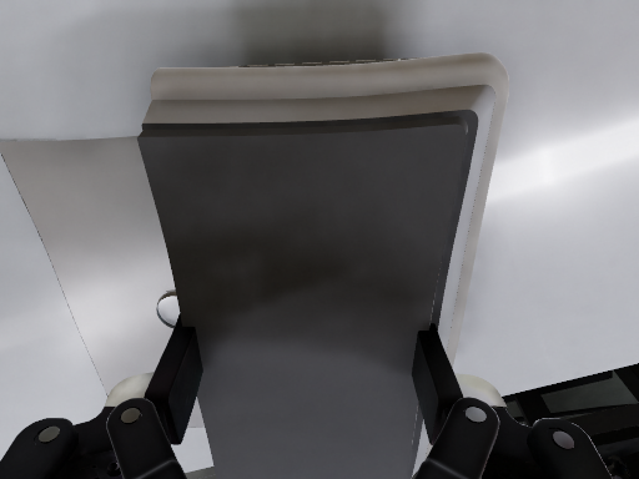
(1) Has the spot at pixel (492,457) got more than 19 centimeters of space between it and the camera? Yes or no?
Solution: no
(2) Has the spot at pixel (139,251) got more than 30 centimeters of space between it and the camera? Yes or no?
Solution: no
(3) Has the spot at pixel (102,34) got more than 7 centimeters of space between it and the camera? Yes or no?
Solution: yes
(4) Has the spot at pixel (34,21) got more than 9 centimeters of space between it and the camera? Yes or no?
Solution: yes
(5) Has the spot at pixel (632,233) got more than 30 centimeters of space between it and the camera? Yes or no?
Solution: no
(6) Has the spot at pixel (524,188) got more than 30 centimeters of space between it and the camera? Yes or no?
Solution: no
